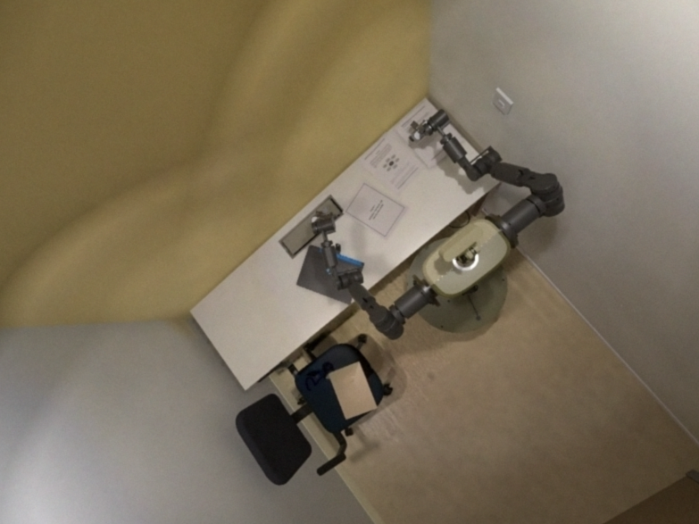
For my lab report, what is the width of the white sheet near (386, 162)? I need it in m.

Roughly 0.21 m.

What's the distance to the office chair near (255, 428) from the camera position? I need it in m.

That's 1.96 m.

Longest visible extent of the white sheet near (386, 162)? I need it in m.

It's 0.29 m long.

